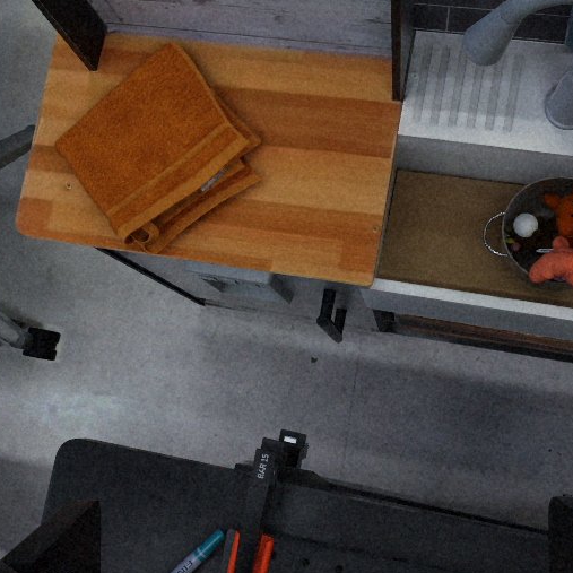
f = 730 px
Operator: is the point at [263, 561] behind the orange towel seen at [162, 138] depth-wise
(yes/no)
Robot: no
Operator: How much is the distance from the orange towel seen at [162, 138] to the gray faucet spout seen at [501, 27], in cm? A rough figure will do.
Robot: 36 cm
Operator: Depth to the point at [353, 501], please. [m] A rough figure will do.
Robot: 0.55 m
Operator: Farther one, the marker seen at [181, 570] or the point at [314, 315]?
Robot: the point at [314, 315]
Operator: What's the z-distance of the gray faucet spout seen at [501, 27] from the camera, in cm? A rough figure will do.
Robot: 57 cm
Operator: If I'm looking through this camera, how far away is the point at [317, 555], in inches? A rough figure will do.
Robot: 21 in
